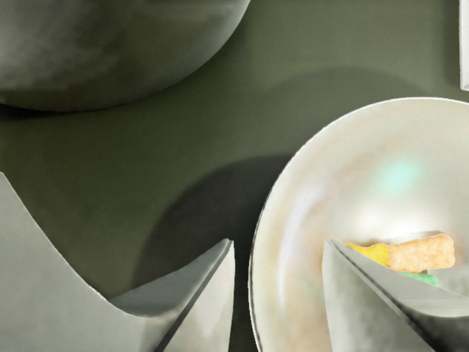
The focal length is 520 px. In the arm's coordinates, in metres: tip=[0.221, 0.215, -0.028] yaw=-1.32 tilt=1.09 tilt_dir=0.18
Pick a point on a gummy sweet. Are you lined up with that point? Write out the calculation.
Gummy sweet: pixel (436, 256)
Going straight down, the gripper lands at: (260, 270)
Gap right in the image ≈ 0.073 m
Gap up in the image ≈ 0.010 m
Image right, in the arm's axes = (cos(yaw), sin(yaw)) = (cos(-1.32), sin(-1.32)) = (0.248, -0.969)
Image up, in the arm's axes = (-sin(yaw), cos(yaw)) = (0.969, 0.248)
Move = gap right * image right + gap up * image up = 0.073 * (0.248, -0.969) + 0.010 * (0.969, 0.248) = (0.028, -0.068) m
Target = tip + move = (0.221, 0.215) + (0.028, -0.068) = (0.249, 0.147) m
Distance to move = sqrt(0.028^2 + (-0.068)^2) = 0.074 m
Lined up (within 0.02 m)? 0.074 >= 0.02, so no
